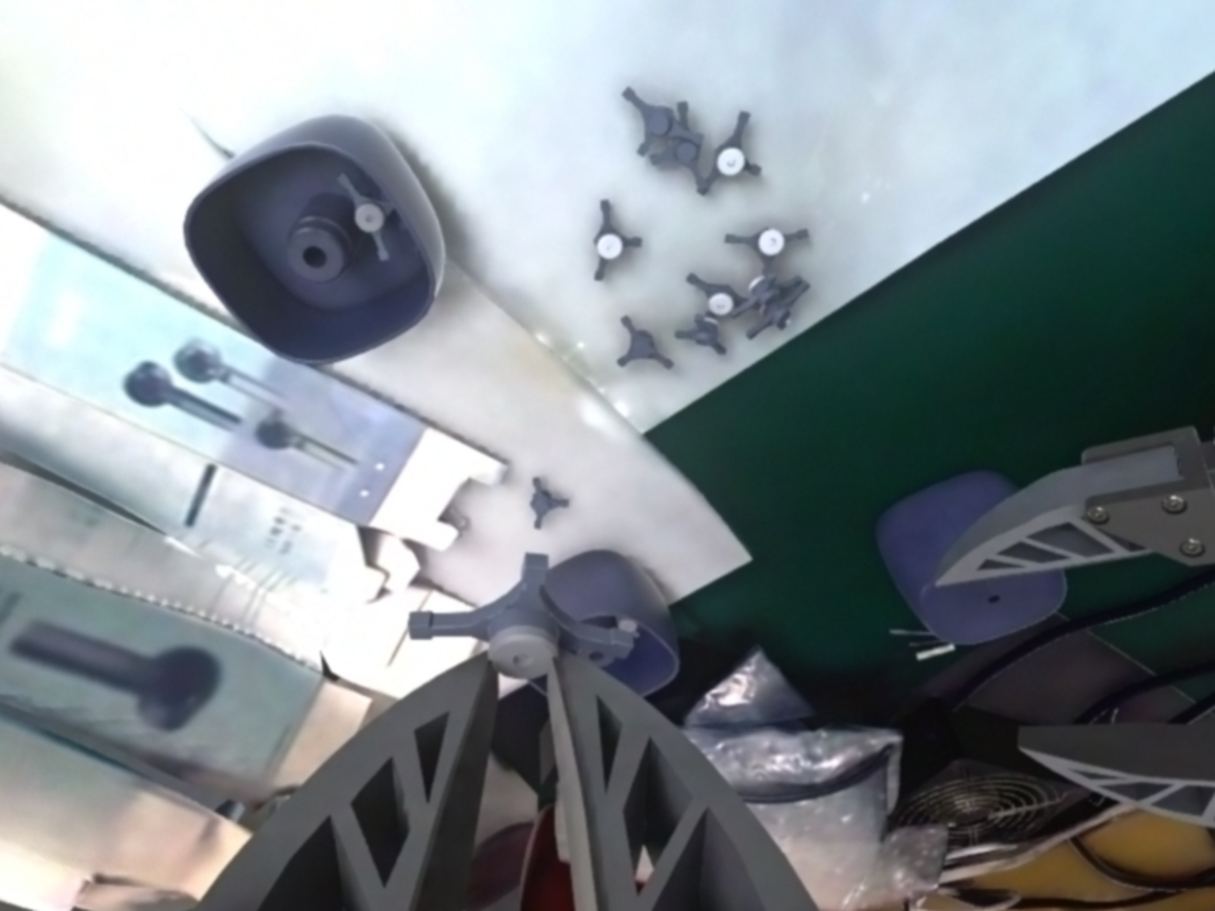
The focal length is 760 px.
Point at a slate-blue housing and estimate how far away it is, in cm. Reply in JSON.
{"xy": [292, 284], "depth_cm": 34.4}
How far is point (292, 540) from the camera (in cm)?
43.0
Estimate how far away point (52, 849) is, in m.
0.377
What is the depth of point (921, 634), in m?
0.524
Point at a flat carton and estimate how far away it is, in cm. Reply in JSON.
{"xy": [198, 395], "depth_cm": 36.8}
